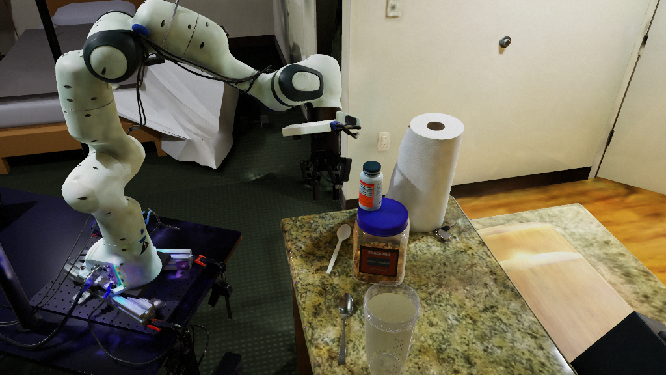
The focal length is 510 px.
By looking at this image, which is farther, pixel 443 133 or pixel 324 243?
pixel 324 243

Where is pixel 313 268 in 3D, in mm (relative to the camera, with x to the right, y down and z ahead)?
(-48, 195, 1224)

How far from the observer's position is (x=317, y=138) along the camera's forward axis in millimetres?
1232

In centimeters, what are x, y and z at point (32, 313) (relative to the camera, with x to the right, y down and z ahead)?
(-78.7, 33.0, 133.5)

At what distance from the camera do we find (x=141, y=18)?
1030 millimetres

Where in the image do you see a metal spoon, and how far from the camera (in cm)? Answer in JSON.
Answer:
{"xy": [346, 303], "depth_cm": 112.6}

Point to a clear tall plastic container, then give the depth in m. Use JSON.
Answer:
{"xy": [399, 318], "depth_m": 0.975}

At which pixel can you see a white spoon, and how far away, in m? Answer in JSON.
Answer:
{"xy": [343, 228], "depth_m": 1.332}

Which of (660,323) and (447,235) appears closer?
(660,323)

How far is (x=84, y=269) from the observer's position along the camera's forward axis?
142.9 cm

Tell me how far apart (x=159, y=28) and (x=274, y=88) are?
28.4 centimetres

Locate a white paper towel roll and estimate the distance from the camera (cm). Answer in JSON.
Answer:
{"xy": [432, 136], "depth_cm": 118.0}

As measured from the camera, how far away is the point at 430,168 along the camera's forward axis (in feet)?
3.982

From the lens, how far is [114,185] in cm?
119.6

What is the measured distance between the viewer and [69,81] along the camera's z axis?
3.474 ft

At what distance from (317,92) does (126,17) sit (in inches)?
17.39

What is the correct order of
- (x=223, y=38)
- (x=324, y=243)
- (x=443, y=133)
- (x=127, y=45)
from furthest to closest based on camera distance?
(x=324, y=243)
(x=443, y=133)
(x=223, y=38)
(x=127, y=45)

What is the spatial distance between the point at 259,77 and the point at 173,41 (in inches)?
10.26

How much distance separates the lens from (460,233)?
4.363 ft

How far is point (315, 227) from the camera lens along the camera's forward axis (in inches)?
53.08

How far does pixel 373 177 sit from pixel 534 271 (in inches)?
22.43
